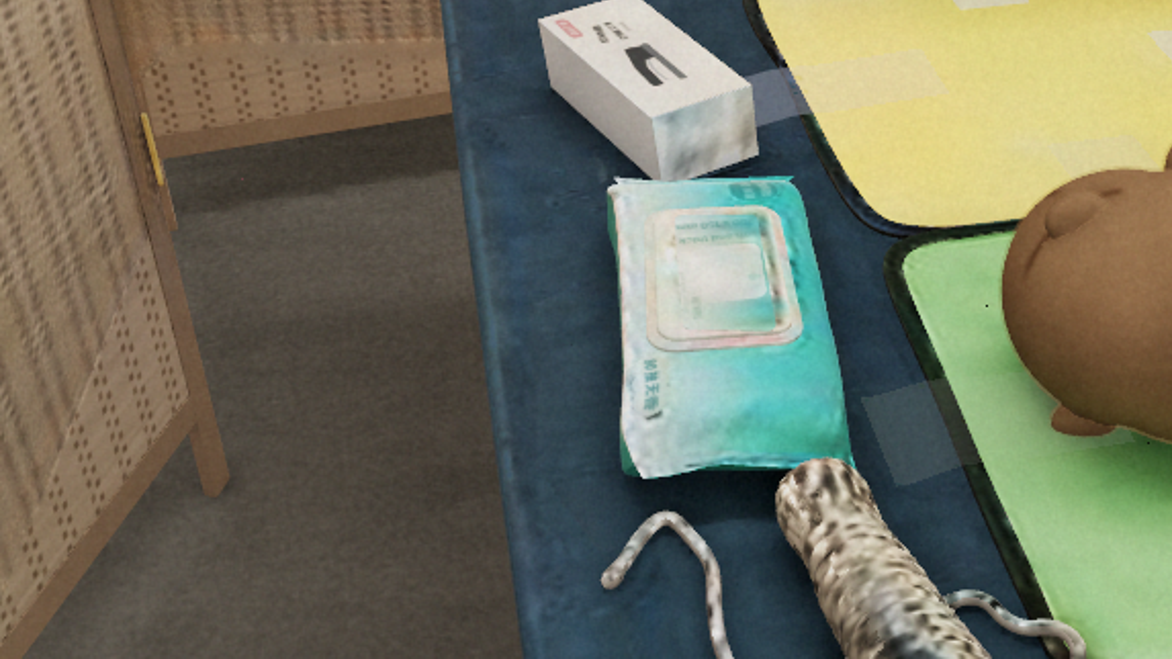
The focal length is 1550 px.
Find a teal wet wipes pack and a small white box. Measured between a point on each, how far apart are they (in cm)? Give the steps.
Teal wet wipes pack: at (768, 342), depth ≈ 65.8 cm
Small white box: at (608, 39), depth ≈ 86.5 cm
Gap in the image plane ≈ 17.3 cm
Depth gap = 86.5 − 65.8 = 20.7 cm
Straight-line distance = √(gap in the image plane² + depth gap²) = √(17.3² + 20.7²) = 27.0 cm
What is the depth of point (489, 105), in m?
0.900
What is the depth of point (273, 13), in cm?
193.4
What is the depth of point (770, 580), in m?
0.607
